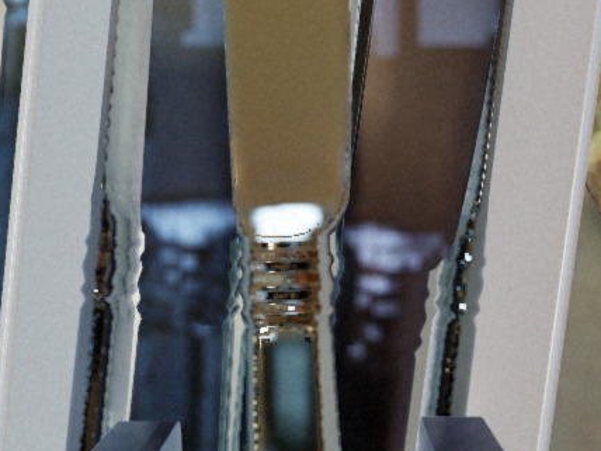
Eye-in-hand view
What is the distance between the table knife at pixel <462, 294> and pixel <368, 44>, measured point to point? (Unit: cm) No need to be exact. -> 4
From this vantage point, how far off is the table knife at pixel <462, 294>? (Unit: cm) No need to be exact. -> 16
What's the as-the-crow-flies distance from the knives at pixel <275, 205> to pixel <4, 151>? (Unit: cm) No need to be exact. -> 5
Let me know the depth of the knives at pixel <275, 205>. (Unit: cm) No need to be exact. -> 15
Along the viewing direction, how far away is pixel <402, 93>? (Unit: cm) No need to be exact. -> 16
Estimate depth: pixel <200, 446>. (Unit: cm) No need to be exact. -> 16
